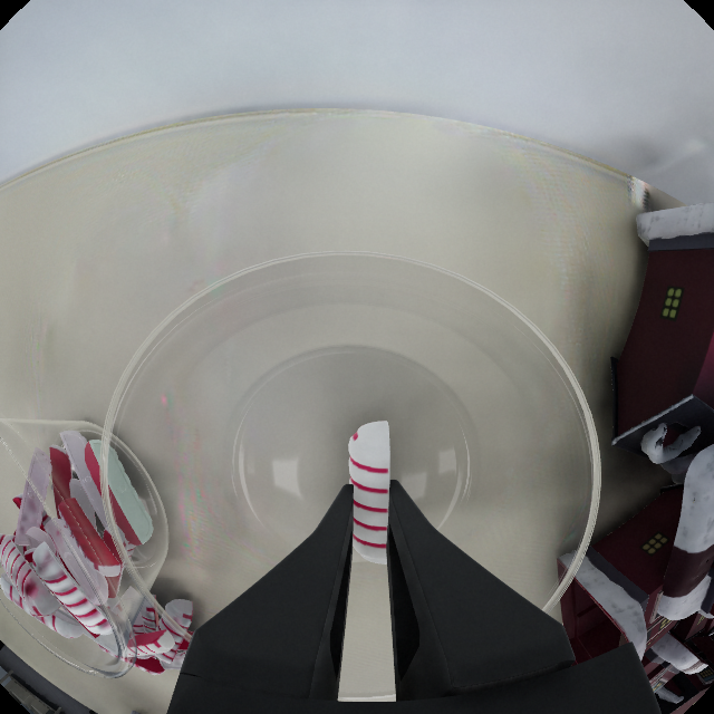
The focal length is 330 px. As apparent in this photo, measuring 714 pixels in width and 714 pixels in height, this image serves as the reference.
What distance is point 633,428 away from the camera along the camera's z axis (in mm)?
97

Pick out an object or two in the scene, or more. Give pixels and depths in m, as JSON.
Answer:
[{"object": "striped half shell", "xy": [74, 597], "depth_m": 0.073}, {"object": "striped half-cylinder", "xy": [373, 459], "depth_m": 0.096}]

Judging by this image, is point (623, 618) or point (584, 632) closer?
point (623, 618)

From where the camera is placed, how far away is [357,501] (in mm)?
101

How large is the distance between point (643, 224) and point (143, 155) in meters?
0.258

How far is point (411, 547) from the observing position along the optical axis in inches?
2.37

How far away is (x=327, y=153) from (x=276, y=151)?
23 mm

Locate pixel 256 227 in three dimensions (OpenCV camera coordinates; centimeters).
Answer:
(-4.2, -5.4, 12.7)

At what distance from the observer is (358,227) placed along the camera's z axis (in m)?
0.127

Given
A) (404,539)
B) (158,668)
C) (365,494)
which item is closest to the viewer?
(404,539)

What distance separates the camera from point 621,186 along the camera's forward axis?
0.406 feet

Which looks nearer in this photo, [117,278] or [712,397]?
[712,397]

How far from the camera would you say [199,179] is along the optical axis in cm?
12.7

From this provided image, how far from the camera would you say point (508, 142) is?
0.125 m

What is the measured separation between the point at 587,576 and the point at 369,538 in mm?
112

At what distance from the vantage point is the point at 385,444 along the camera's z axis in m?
0.097

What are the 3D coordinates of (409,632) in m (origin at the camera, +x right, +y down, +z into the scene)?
(0.014, 0.075, 0.068)

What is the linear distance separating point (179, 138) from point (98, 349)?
11.3 cm
